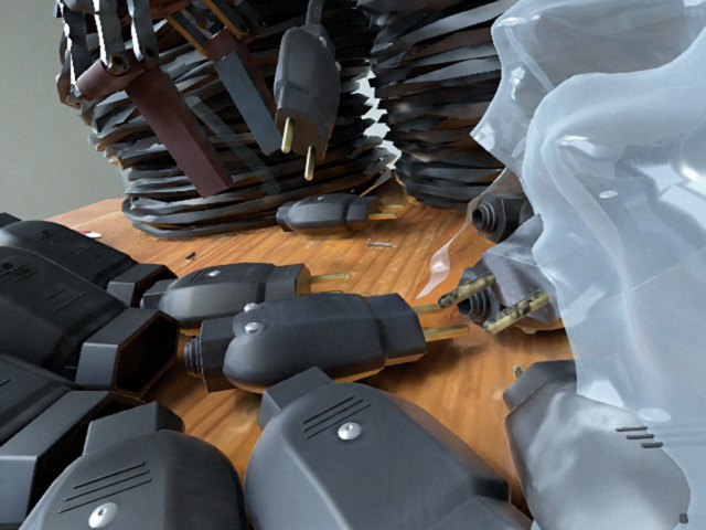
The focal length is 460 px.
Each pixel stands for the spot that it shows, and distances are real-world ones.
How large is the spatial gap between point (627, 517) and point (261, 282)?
0.488 ft

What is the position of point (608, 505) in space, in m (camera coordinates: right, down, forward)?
(0.036, 0.034, 0.064)

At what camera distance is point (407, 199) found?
376 mm

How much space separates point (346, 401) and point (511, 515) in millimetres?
39

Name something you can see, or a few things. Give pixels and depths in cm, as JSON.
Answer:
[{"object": "black plug", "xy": [340, 205], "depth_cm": 29.7}]

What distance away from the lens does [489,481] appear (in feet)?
0.271

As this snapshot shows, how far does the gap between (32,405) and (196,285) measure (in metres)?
0.080

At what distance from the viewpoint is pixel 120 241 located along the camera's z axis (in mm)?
399

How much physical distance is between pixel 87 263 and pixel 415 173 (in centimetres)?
21.4

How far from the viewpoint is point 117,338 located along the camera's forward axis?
0.501ft

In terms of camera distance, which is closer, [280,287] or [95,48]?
[280,287]

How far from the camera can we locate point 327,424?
3.76 inches

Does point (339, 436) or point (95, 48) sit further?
point (95, 48)

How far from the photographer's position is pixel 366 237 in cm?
29.5

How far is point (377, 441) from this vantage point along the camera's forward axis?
8.9 centimetres

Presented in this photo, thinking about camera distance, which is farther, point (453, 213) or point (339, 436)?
point (453, 213)

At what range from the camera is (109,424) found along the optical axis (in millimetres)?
105

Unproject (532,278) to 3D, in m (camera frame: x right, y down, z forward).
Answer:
(0.045, 0.003, 0.116)
